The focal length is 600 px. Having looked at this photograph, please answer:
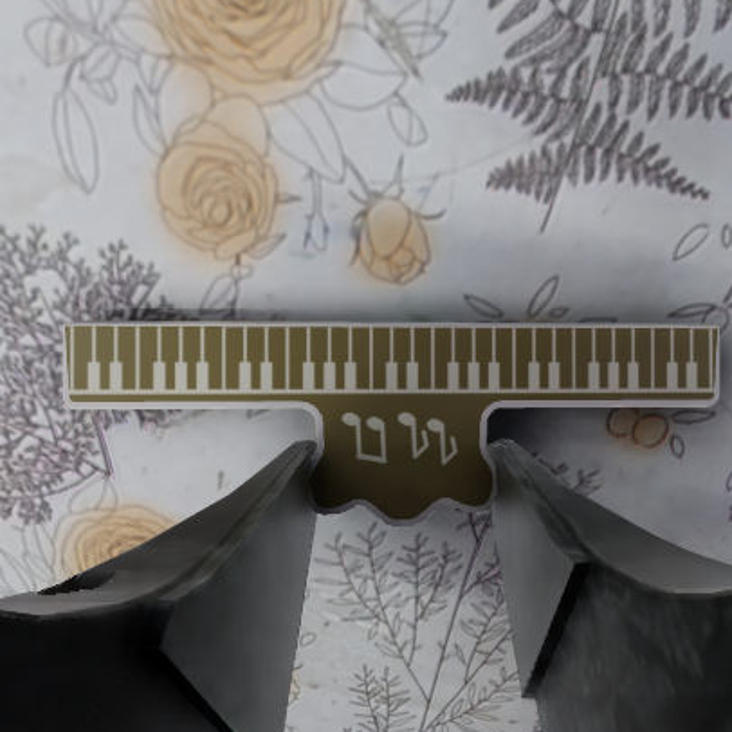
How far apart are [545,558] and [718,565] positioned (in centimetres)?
2.8

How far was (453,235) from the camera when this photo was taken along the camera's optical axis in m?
0.137

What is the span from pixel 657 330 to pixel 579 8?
70 millimetres

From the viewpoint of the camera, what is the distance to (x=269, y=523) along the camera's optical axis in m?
0.103

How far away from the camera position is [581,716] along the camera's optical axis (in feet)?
0.273

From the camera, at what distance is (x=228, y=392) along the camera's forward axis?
0.139m

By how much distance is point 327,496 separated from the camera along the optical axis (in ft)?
0.448

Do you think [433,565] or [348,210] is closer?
[348,210]

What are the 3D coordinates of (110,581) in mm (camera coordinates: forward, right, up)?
(75, -30, -26)

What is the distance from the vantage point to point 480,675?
0.181 meters

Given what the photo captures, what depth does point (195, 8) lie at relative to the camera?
0.128m

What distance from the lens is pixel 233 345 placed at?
0.456ft

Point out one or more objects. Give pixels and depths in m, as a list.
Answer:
- piano-key patterned holder (386, 430): 0.136 m

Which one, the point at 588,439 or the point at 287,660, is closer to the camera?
the point at 287,660

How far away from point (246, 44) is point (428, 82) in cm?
3.8

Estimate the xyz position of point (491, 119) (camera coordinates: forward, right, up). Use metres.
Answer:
(0.128, 0.027, 0.053)

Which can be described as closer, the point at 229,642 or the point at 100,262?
the point at 229,642

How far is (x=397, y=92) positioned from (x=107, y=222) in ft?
0.234
